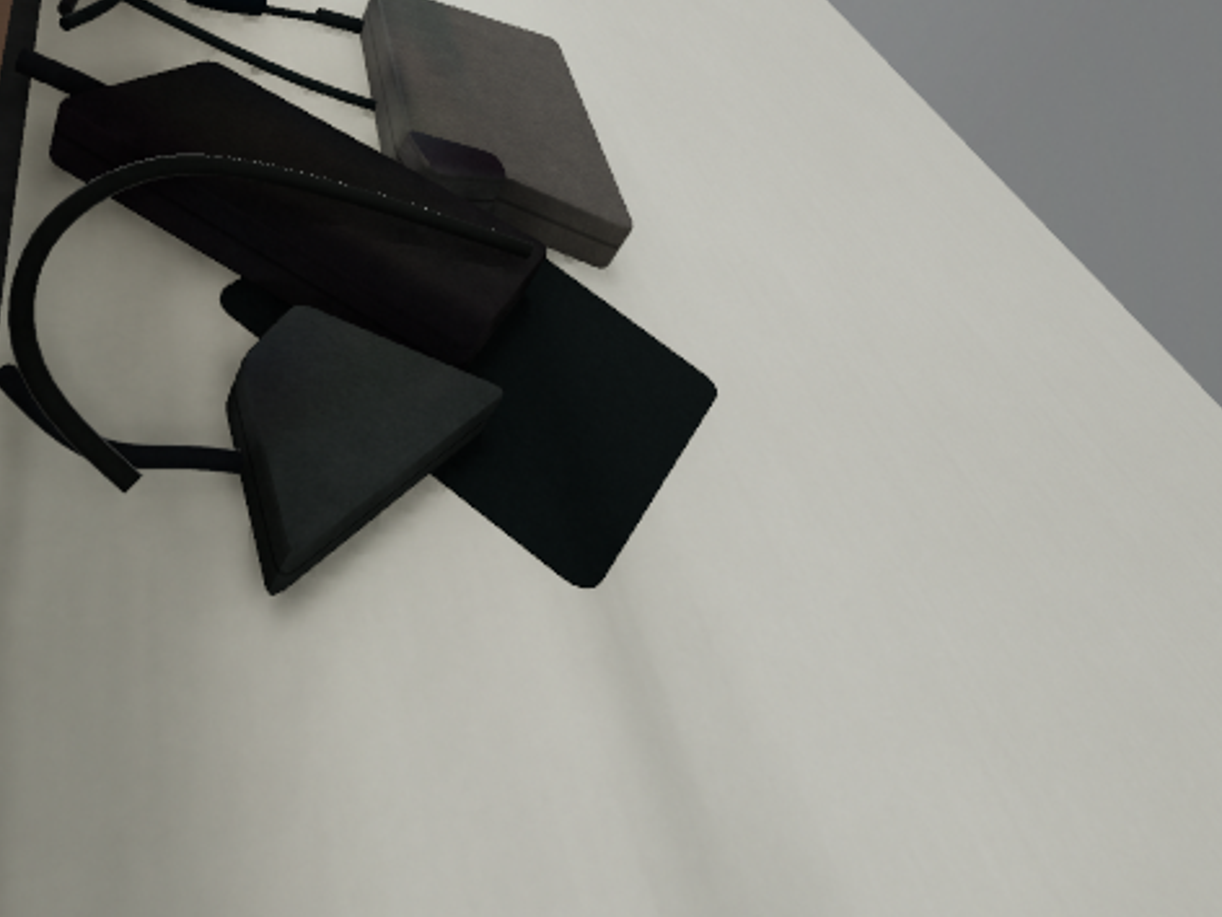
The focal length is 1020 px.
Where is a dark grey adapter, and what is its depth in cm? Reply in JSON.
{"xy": [332, 387], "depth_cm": 30.0}
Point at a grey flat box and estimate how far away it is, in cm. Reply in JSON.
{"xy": [511, 112], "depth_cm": 48.0}
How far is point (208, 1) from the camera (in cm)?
47.1
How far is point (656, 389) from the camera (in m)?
0.41
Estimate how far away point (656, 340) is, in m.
0.44
